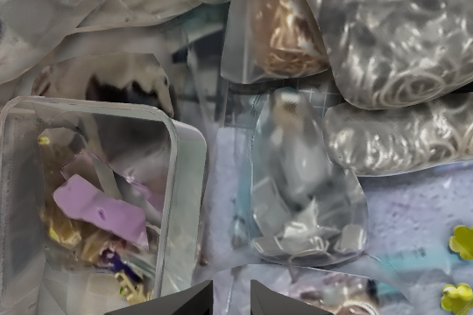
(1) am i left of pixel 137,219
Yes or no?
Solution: No.
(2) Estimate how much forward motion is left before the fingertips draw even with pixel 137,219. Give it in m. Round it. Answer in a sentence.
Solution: To be level with pixel 137,219, the gripper must still advance 0.07 metres.
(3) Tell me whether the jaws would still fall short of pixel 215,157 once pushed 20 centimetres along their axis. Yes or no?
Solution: No.
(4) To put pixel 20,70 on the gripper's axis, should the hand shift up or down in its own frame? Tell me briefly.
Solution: Move the gripper up.
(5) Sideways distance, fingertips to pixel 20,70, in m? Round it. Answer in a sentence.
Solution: I need to move sideways to line up with pixel 20,70, and the move is 0.15 metres left.
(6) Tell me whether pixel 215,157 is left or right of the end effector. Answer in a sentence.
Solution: Horizontally, pixel 215,157 is offset from the gripper to the left.
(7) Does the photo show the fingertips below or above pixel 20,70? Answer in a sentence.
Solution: In the photo, the fingertips are below pixel 20,70.
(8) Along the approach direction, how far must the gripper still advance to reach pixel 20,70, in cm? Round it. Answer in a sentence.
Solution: Moving straight along its axis, the tool tip reaches the level of pixel 20,70 after 9 centimetres.
